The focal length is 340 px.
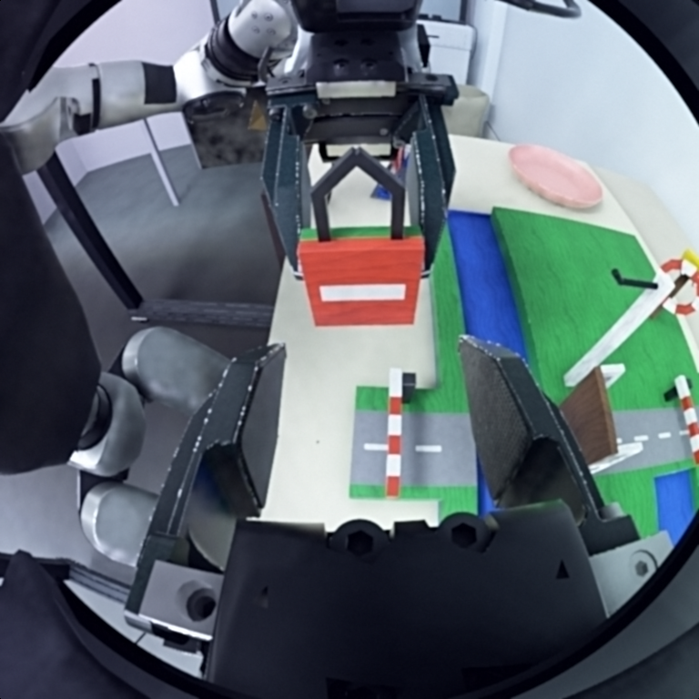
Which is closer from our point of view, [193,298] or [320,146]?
[320,146]

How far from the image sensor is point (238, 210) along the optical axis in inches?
67.05

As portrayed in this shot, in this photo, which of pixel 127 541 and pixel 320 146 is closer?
pixel 320 146

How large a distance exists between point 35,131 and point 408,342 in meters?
0.382

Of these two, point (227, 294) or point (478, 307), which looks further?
point (227, 294)

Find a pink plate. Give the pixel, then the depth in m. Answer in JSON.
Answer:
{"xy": [575, 185], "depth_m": 0.485}

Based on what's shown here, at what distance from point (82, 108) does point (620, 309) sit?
57.3cm

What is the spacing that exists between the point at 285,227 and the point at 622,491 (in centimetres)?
33.3

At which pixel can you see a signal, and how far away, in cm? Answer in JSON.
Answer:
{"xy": [379, 282], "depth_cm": 10.9}

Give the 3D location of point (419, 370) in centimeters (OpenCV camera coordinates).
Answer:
(6.6, 2.0, 31.7)

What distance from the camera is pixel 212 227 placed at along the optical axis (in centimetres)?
164.6

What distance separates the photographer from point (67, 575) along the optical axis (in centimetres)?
64.3

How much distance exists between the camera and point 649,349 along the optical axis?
28.7 centimetres

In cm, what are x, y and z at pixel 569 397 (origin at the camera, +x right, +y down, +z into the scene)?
(17.0, 3.7, 22.3)

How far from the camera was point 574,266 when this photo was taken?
349 millimetres

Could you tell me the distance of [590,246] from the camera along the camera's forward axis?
14.51 inches

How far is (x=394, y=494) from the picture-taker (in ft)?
0.662

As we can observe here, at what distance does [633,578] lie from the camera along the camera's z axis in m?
0.027

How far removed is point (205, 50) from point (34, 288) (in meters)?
0.224
